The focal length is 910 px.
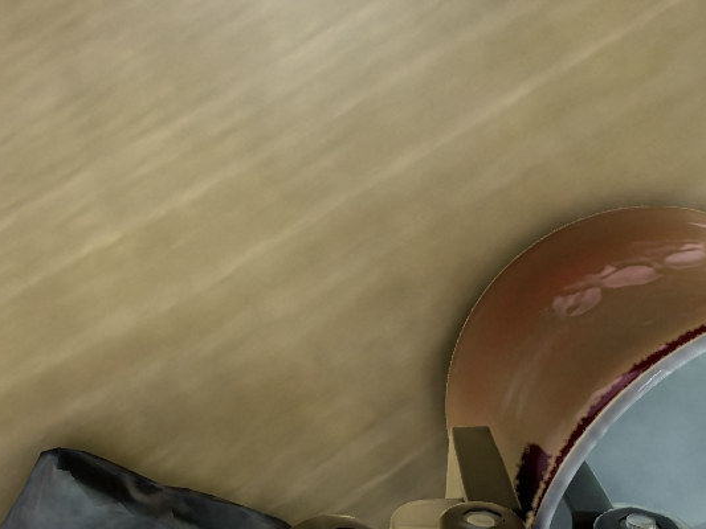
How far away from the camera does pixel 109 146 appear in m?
0.209

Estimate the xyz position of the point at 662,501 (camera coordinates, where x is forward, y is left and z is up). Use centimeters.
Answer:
(21.8, -7.5, -5.7)

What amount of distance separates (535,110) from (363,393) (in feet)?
0.256

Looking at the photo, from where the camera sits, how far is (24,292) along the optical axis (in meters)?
0.215

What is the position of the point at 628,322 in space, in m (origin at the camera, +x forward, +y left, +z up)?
(0.152, -0.046, -0.010)

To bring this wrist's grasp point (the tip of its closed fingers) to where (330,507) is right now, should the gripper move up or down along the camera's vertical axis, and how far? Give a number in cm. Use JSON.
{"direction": "down", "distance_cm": 2.0}

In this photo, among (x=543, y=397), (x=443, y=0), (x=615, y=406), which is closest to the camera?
(x=615, y=406)

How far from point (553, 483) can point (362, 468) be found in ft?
0.340

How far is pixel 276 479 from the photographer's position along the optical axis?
22.4 cm

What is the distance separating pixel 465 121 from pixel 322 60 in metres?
0.035

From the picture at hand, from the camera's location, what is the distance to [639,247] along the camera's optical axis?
18.4cm

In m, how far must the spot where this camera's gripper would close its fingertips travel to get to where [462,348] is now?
0.045

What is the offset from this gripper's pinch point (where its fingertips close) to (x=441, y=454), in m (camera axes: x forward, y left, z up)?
(0.054, 0.006, -0.007)

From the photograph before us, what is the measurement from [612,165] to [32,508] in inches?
6.07

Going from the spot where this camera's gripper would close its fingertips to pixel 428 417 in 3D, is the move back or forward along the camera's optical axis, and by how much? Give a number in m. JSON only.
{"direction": "forward", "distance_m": 0.052}

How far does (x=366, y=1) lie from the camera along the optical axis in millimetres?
202

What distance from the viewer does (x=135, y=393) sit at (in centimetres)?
22.0

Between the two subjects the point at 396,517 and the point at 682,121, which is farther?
the point at 682,121

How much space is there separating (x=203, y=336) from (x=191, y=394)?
0.015 m

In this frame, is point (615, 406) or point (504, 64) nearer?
point (615, 406)

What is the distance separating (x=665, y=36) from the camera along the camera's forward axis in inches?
8.00

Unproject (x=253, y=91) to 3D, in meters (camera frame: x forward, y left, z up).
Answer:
(0.206, 0.022, 0.039)

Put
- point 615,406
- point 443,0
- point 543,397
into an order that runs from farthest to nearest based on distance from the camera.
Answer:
point 443,0, point 543,397, point 615,406

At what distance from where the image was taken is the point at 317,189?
0.210m

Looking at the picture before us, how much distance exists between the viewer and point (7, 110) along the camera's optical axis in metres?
0.207

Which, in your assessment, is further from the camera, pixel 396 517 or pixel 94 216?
pixel 94 216
